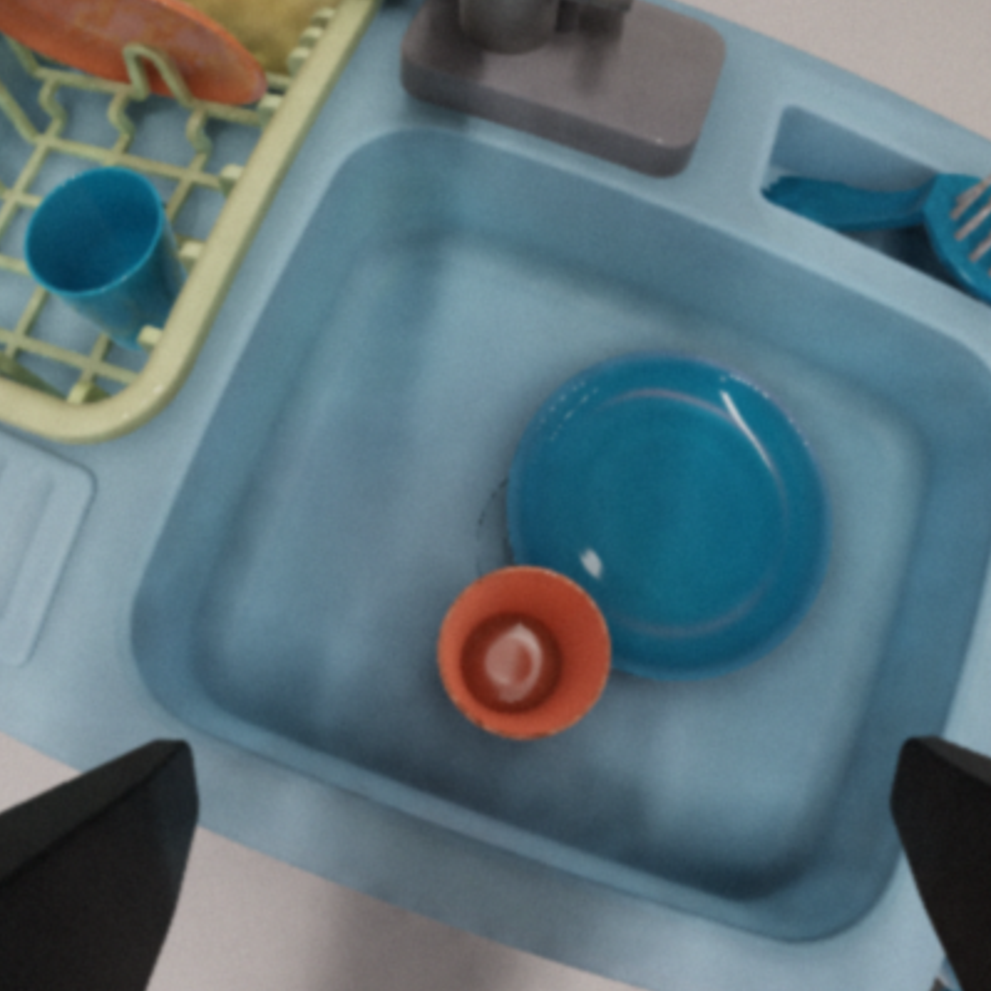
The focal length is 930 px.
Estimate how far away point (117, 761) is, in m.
0.10
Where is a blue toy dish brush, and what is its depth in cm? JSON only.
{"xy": [959, 209], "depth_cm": 21.5}
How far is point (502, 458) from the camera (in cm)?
27.9
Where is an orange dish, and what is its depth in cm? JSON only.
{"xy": [90, 26], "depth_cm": 23.6}
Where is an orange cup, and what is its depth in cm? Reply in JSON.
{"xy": [512, 647], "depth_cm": 26.8}
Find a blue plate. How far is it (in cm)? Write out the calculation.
Pixel: (711, 574)
Opposite edges: (559, 385), (789, 634)
Size in the image = √((789 - 559)² + (634 - 385)²) = 339 px
Actual size ≈ 10.0 cm
Depth = focal length · actual size / size in the image = 930 · 10.0 / 339 = 27.4 cm
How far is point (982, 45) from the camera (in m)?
0.34
